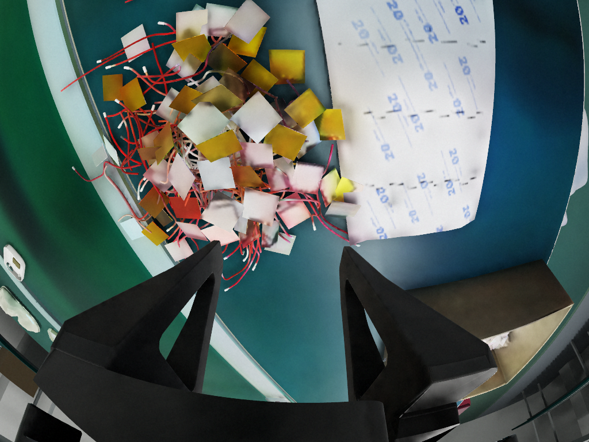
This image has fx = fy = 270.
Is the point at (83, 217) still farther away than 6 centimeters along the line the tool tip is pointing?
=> yes
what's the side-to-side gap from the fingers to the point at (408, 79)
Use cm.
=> right: 7.7 centimeters
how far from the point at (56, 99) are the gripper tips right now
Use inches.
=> roughly 9.3 inches
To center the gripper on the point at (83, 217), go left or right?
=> left
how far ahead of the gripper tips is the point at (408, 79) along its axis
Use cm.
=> roughly 8.1 centimeters
